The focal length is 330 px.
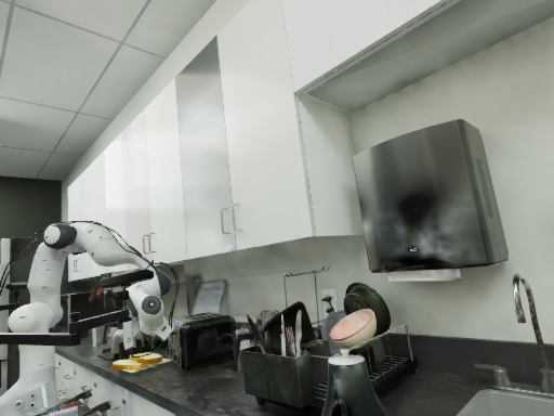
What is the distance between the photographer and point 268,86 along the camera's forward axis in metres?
1.21

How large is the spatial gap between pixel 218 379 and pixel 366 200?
82.2 centimetres

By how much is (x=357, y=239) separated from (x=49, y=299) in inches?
49.50

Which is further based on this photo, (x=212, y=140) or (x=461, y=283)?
(x=212, y=140)

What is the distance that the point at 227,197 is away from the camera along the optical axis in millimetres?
1368

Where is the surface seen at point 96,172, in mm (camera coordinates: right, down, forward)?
(-1468, -287, 2717)

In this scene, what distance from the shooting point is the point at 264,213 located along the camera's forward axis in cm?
119.9

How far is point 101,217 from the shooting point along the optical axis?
2592 mm

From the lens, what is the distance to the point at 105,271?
97.28 inches

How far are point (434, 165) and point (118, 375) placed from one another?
4.781 ft

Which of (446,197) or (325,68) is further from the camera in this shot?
(325,68)

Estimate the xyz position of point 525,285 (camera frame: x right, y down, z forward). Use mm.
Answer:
(612, 191, 822)

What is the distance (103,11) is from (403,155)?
6.935ft

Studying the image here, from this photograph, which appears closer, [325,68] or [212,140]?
[325,68]

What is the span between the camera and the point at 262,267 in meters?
1.68

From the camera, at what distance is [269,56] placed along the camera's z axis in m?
1.21

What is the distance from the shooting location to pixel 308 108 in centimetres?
115.5
